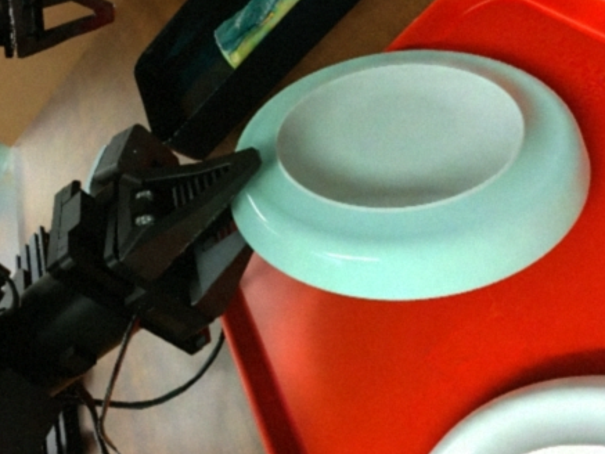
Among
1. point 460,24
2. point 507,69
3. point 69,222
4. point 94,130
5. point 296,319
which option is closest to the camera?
point 69,222

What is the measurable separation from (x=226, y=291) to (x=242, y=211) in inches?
1.76

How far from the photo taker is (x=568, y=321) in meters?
0.235

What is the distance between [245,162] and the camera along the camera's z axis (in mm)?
240

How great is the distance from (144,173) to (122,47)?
0.568 meters

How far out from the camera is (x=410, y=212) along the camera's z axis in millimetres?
216

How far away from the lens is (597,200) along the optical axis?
250 mm

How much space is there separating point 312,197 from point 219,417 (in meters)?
0.189

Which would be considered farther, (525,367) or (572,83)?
(572,83)

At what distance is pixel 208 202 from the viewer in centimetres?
23.1

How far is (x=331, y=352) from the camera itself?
30.2 cm

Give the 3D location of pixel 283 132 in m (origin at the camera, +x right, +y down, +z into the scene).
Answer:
(-0.011, -0.052, 0.273)

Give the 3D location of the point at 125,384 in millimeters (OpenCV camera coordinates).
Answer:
(-151, 134, 413)

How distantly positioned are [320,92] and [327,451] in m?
0.206

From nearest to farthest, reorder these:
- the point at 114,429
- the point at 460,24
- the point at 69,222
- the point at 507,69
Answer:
the point at 69,222, the point at 507,69, the point at 460,24, the point at 114,429

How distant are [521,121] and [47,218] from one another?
61.0 cm

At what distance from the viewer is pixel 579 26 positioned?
0.294 metres

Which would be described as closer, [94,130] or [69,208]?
[69,208]

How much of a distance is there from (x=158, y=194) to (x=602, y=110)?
235mm

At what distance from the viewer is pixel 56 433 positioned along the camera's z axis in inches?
16.51

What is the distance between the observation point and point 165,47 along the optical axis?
0.564 meters

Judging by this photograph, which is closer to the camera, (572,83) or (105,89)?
(572,83)

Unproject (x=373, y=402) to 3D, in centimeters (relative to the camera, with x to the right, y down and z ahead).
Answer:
(3.8, 9.6, 27.3)
